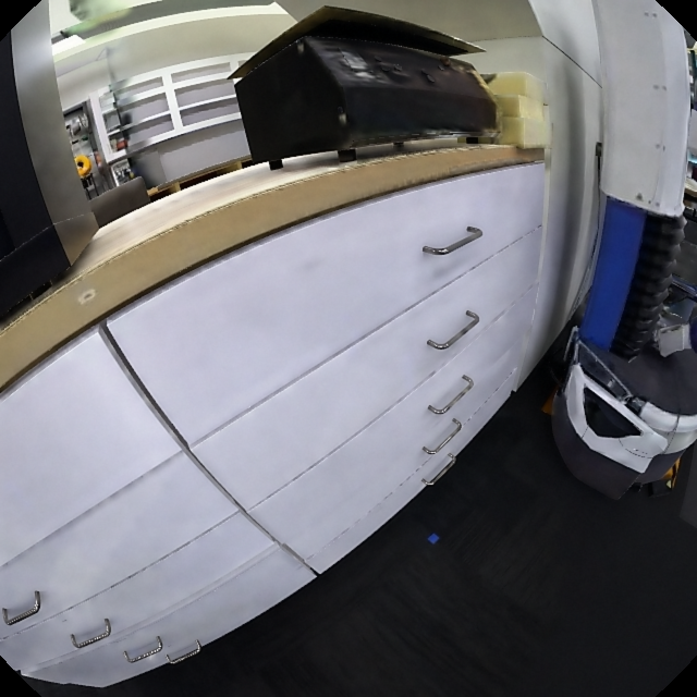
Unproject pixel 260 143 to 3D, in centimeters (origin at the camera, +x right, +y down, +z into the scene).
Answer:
(-12.9, -30.2, 39.2)

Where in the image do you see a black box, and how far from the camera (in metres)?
(316,110), 0.281 metres

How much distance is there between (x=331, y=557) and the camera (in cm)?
60.1

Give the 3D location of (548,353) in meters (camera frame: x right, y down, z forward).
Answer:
(0.868, 0.021, 1.204)

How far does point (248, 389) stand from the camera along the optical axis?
11.46 inches

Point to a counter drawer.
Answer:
(502,393)

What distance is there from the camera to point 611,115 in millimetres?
368

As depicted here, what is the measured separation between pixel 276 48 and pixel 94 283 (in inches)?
14.56

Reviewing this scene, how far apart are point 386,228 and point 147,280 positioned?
233 mm

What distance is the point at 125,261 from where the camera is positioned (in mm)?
181

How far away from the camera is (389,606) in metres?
0.613

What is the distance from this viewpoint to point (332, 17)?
21.0 cm

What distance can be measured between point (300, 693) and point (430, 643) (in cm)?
34.5

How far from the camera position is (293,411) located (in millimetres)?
336

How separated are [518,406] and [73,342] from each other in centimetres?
120.2

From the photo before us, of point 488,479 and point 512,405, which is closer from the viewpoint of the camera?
point 488,479

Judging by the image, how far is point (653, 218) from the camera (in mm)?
424

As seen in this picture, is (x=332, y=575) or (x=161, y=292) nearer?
(x=161, y=292)

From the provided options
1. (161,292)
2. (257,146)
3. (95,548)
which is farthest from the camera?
(257,146)
